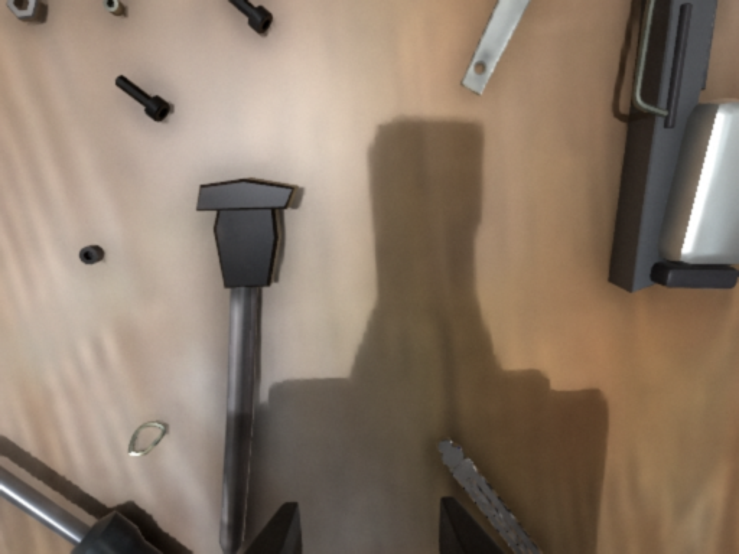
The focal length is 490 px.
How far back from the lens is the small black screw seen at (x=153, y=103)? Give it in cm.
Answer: The depth is 11.2cm.
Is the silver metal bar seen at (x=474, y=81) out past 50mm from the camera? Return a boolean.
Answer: True
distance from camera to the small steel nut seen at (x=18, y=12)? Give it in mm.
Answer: 109mm from the camera.
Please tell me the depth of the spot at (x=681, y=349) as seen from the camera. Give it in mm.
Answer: I'd say 138mm.
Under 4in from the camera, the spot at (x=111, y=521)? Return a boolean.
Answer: False
